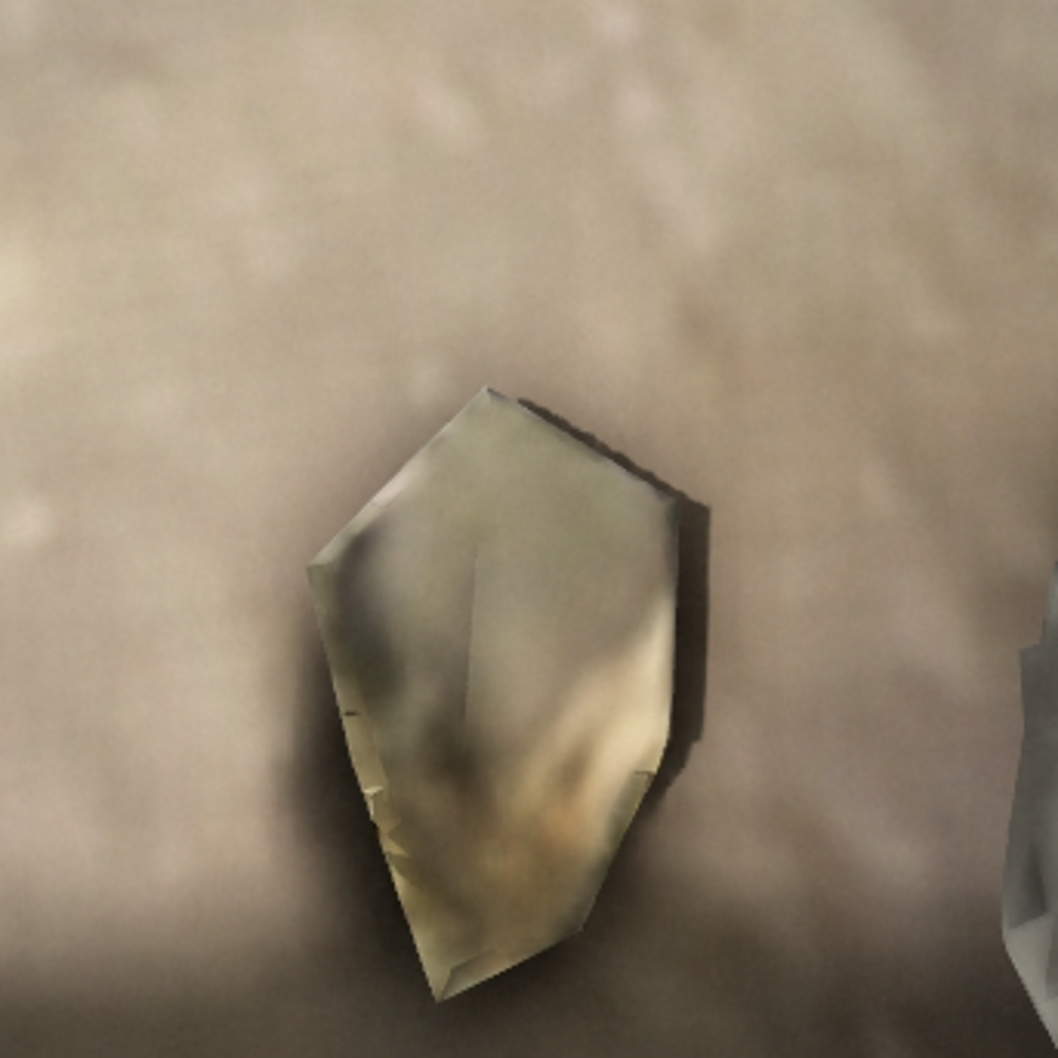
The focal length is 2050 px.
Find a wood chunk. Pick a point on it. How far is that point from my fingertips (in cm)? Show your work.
Where the fingertips would meet: pixel (422, 752), depth ~ 7.0 cm
Wood chunk: pixel (436, 661), depth ~ 11.8 cm
Forward = object depth - fingertip depth = 11.8 - 7.0 = 4.8 cm
Right of the fingertips ~ 0.2 cm
Down from the fingertips ~ -0.4 cm
Straight-line distance = sqrt(forward**2 + right**2 + down**2) = sqrt(4.8**2 + 0.2**2 + (-0.4)**2) = 4.8 cm
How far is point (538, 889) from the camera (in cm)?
11.8
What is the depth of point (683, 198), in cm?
13.1
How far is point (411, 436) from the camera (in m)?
0.130
